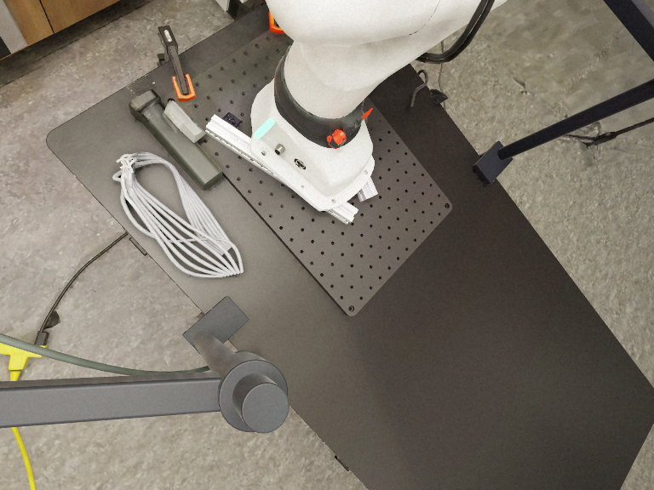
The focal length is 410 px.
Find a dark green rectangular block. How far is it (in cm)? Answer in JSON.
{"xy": [195, 164], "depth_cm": 60.9}
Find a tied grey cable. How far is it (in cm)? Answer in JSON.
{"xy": [195, 210], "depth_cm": 62.5}
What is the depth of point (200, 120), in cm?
64.1
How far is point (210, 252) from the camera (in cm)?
63.4
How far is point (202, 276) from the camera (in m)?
0.616
